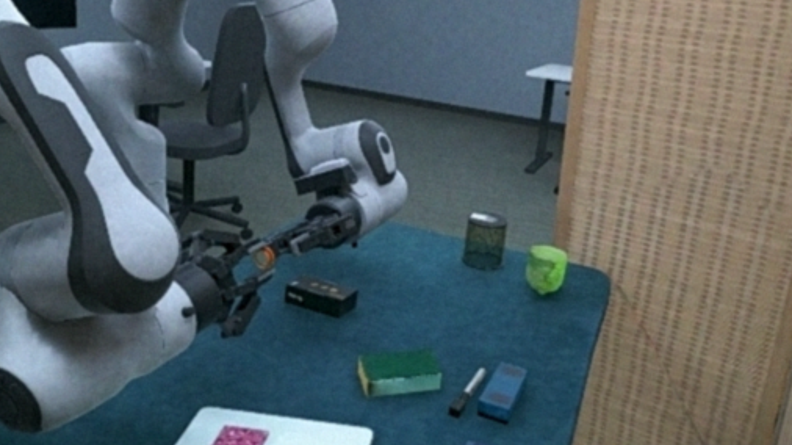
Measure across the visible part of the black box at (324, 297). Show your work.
Physical size ≈ 12.2 cm
Opposite edges: (285, 286), (355, 306)
Size in the image = sqrt((355 - 285)^2 + (306 - 286)^2) = 73 px
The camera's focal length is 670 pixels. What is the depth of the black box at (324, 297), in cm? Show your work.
Depth = focal length * physical size / size in the image = 670 * 12.2 / 73 = 112.0 cm
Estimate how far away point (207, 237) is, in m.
0.776
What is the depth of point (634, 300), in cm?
141.4
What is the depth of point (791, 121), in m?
1.217
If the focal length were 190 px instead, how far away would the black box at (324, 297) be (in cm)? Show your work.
Depth = focal length * physical size / size in the image = 190 * 12.2 / 73 = 31.8 cm
